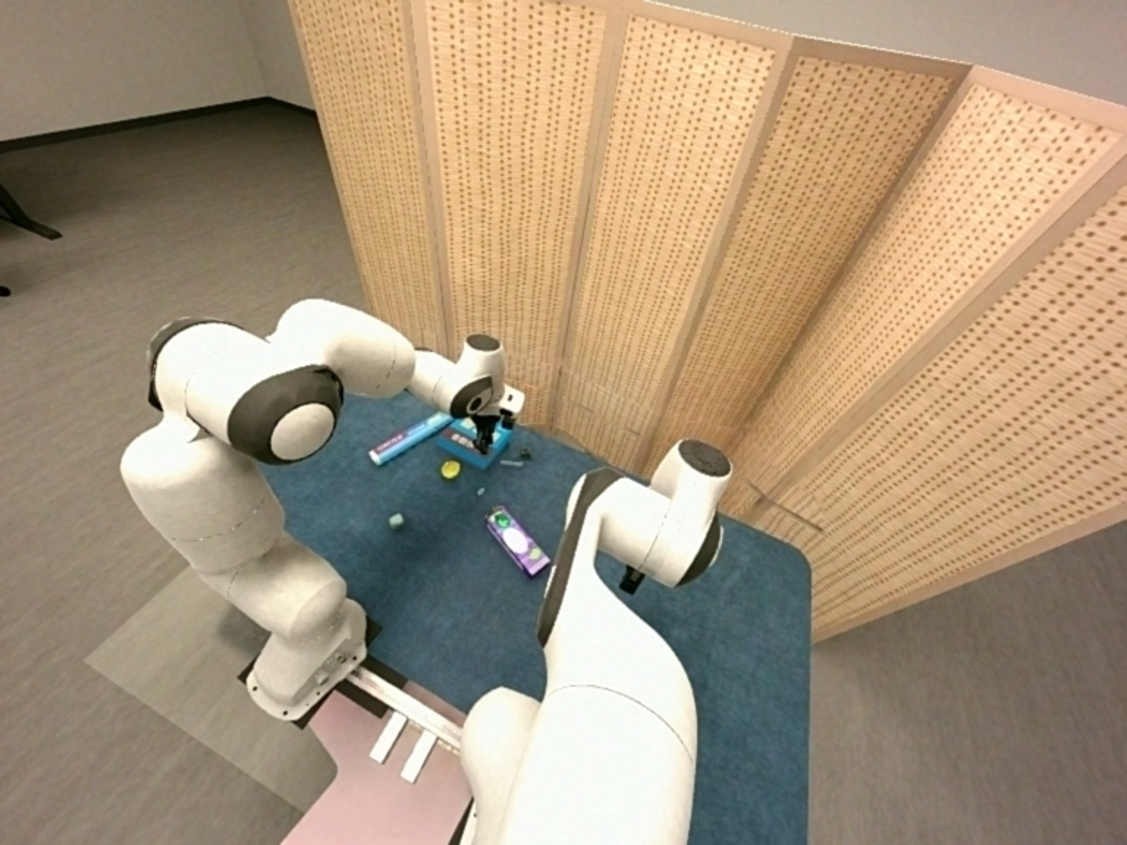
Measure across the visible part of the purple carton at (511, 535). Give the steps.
Real size: about 19.3 cm
Opposite edges: (493, 513), (541, 572)
Size in the image = sqrt((541 - 493)^2 + (572 - 513)^2) = 76 px
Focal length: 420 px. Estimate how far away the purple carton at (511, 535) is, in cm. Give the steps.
Distance = focal length * real size / size in the image = 420 * 19.3 / 76 = 106.7 cm
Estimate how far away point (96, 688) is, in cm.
133.9
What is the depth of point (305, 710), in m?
0.783
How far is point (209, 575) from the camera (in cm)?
57.4
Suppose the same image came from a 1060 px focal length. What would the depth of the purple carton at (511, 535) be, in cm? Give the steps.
Distance = focal length * real size / size in the image = 1060 * 19.3 / 76 = 269.2 cm
